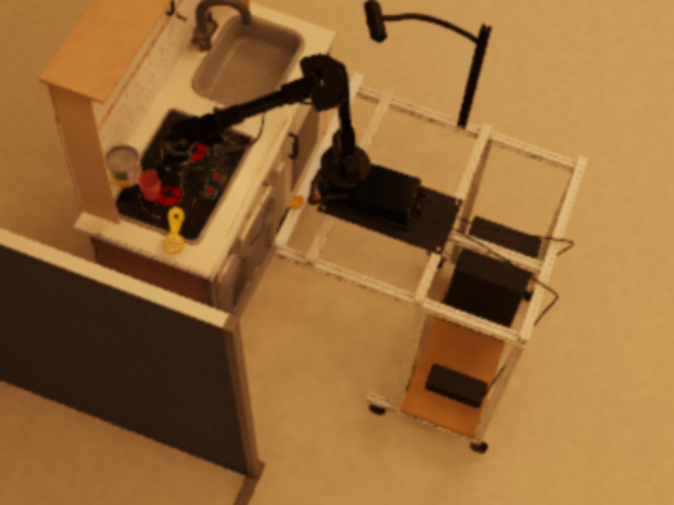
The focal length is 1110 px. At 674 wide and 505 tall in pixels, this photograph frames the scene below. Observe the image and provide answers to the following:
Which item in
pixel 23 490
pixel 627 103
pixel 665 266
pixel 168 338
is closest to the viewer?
pixel 168 338

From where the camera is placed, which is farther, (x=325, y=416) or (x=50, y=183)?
(x=50, y=183)

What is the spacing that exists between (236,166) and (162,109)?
0.686 ft

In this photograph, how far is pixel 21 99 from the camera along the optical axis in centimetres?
313.0

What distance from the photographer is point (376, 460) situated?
266.9 cm

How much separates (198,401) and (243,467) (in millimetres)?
402

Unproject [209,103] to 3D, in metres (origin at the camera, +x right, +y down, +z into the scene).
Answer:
(-0.263, -0.310, 2.319)

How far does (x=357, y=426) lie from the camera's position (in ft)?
8.887

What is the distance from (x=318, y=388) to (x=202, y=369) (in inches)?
30.18

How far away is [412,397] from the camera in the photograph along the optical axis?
2.657m

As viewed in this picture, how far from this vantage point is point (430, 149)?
3.120 m

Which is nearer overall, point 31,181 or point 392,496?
point 392,496

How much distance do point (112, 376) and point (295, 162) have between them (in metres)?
0.622

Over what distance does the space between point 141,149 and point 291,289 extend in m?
0.748

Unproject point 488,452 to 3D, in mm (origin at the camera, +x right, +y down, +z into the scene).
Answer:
(367, 484, 2691)

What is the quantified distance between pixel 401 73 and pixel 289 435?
1.155 m

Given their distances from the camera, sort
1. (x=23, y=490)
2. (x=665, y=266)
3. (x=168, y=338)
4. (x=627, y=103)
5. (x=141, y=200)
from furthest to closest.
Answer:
1. (x=627, y=103)
2. (x=665, y=266)
3. (x=23, y=490)
4. (x=141, y=200)
5. (x=168, y=338)

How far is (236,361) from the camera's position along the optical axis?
1905mm

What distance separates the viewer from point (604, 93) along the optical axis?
3.251 meters

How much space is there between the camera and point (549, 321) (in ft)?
9.422

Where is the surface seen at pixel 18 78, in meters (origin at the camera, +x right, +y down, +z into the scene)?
(-0.892, -0.488, 3.165)

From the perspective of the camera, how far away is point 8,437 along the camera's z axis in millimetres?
2657

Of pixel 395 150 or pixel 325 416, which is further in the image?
pixel 395 150
